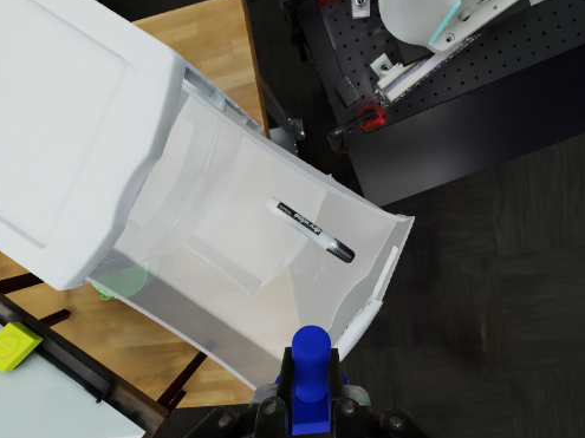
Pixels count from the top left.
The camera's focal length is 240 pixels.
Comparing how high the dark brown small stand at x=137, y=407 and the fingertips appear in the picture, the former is lower.
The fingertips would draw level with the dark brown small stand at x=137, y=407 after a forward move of 8.2 inches.
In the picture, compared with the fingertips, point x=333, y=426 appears lower.
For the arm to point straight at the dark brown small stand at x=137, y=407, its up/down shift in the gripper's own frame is 9.8 inches down.
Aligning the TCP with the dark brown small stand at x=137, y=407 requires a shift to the left.
